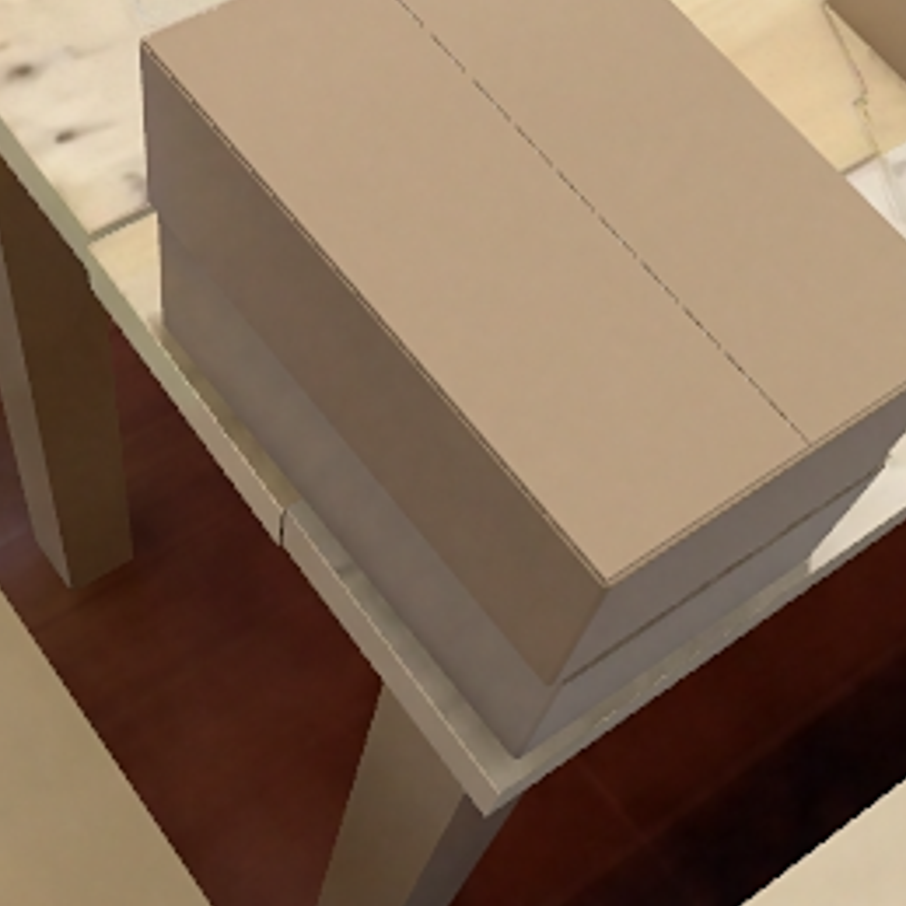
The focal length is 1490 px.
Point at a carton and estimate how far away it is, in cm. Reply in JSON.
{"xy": [348, 176], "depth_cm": 28.3}
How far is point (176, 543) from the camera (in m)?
0.970
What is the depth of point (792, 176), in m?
0.296
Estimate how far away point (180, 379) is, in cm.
38.6
